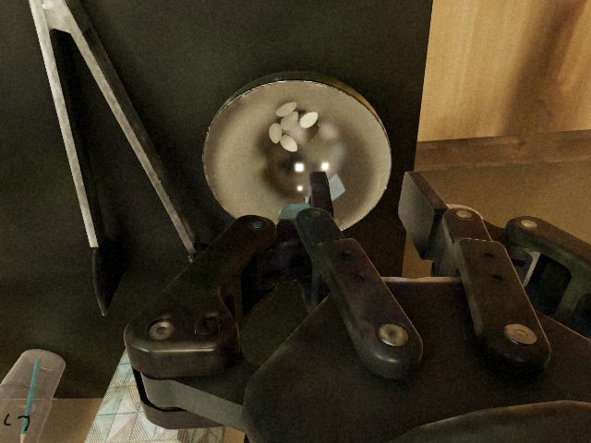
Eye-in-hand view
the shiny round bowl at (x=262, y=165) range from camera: 30 centimetres.
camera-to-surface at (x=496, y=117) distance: 102 centimetres.
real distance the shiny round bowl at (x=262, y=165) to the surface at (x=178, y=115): 7 centimetres.
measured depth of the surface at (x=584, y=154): 98 centimetres.
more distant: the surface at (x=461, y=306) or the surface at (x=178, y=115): The surface at (x=178, y=115).
